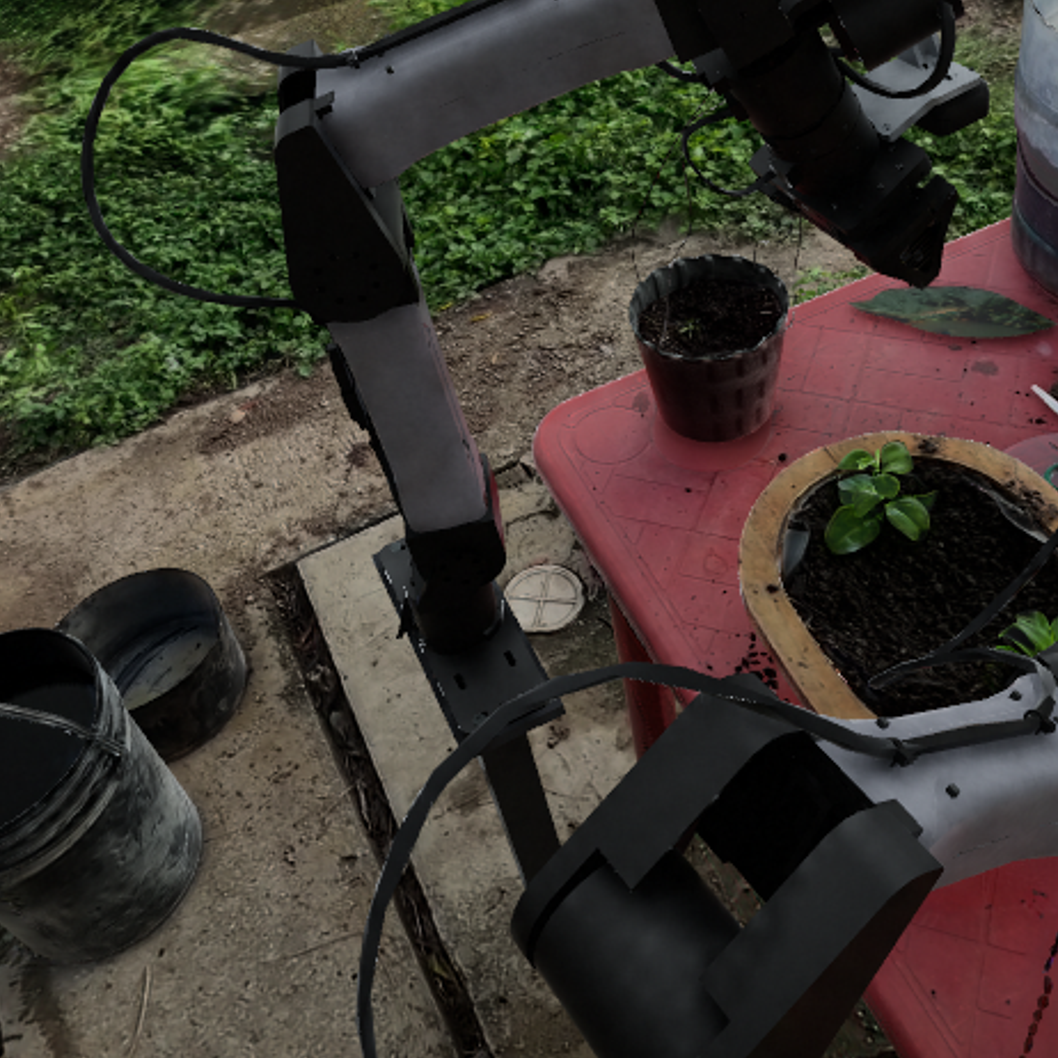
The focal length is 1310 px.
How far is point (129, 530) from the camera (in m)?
2.164
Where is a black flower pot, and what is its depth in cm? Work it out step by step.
Position in the image: (701, 337)
Edge pixels: (692, 256), (749, 432)
Size in the image = √((749 − 692)² + (432 − 256)²) = 185 px
True size ≈ 16.0 cm
Distance = focal length × true size ÷ size in the image = 1310 × 16.0 ÷ 185 = 113.3 cm
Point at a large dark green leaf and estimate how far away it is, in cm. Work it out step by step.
Position in the image: (985, 312)
Edge pixels: (859, 311), (1032, 311)
Size in the image = 1032 − 859 = 173 px
True size ≈ 15.6 cm
Distance = focal length × true size ÷ size in the image = 1310 × 15.6 ÷ 173 = 118.1 cm
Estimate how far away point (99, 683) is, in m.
1.501
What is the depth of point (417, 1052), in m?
1.479
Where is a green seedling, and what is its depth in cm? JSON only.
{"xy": [866, 498], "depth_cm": 90.8}
